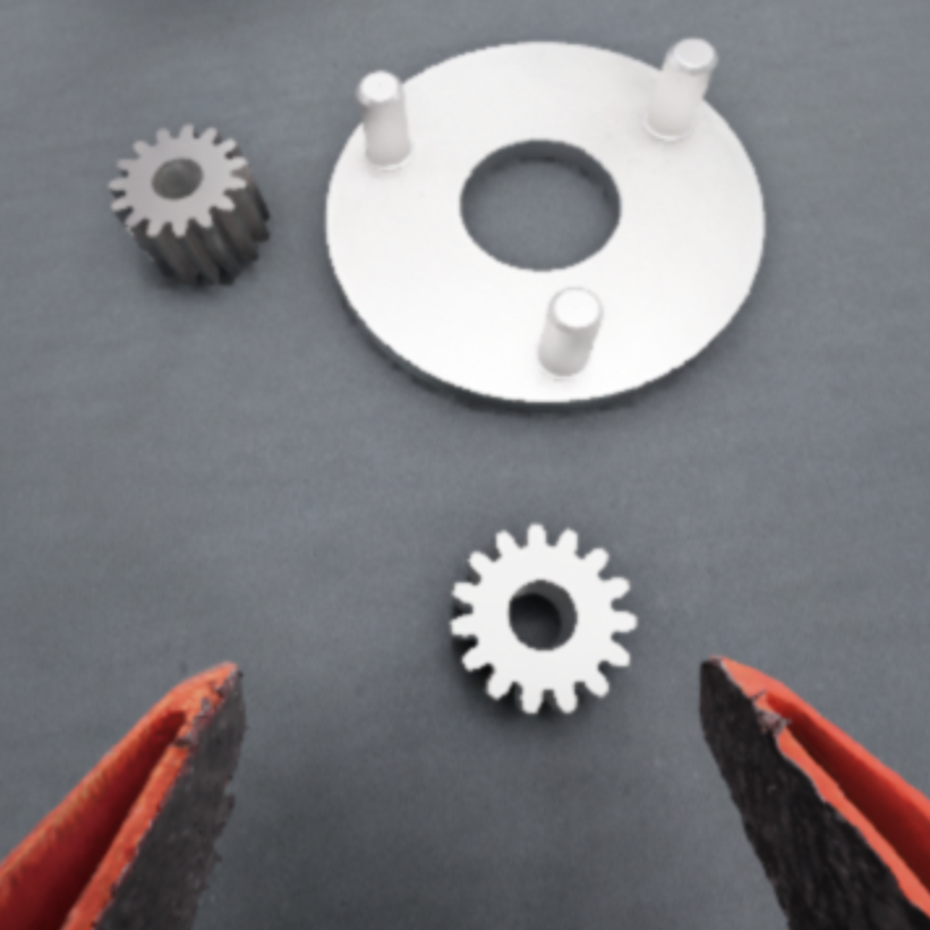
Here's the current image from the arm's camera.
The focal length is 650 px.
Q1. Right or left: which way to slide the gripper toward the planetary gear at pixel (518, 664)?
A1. right

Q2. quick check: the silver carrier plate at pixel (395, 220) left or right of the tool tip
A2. left

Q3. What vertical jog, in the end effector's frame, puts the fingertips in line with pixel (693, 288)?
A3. up 5.3 cm

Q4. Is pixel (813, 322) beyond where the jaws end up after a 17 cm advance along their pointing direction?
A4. no

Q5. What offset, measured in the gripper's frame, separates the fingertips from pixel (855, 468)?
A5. right 11.2 cm / up 0.7 cm / forward 9.0 cm

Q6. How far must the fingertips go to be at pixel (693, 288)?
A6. 14.9 cm

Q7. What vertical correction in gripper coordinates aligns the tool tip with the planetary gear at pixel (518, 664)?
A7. down 2.2 cm

